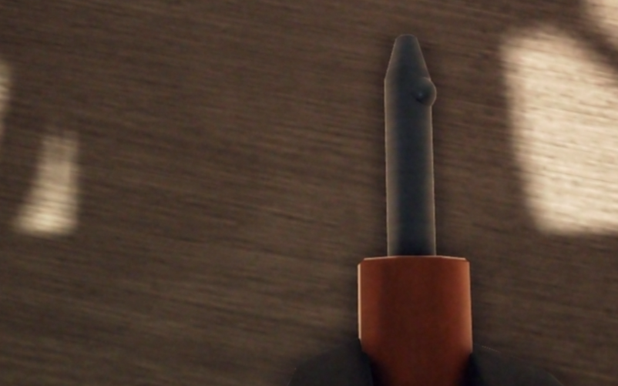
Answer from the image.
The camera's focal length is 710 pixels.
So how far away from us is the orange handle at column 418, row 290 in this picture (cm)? Approx. 6.9 centimeters
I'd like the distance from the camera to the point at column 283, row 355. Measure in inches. Approx. 3.8 inches
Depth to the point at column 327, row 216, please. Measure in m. Approx. 0.099 meters
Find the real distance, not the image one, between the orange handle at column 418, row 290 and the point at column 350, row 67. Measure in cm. Approx. 4.4 centimeters
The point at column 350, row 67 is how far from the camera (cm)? Approx. 10.2 centimeters
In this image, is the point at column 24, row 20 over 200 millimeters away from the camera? No
